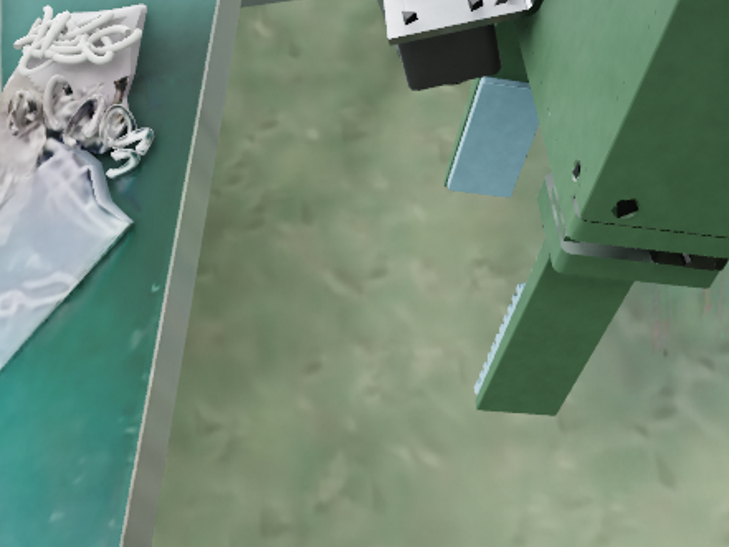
Please estimate how far the surface at 534,344 lies from the flat bag @ 55,252.
43cm.
The surface at 551,35 — depth?
24cm.
What distance is the surface at 123,218 from the camera at?
64cm.
what is distance of the flat bag @ 55,252 to the camera
64cm.
